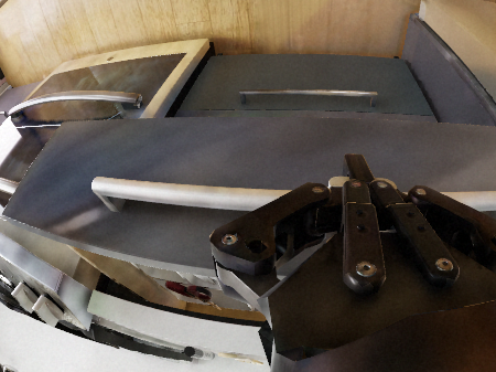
Need to align with point (77, 193): what's my horizontal and vertical correction? Answer in a sentence.
Answer: You'd go 242 mm to the left and 42 mm down.
If I wanted my jaws lined up with point (446, 190), how far would I slide sideways? Tell me briefly.
Answer: Close to 91 mm to the right.
Am I to the right of point (220, 330), meaning I should slide left? (yes/no)
Answer: Yes.
Along the direction of approach, how far does point (220, 330) lie ahead of the tips? Tell me briefly.
Answer: Around 29 mm forward.
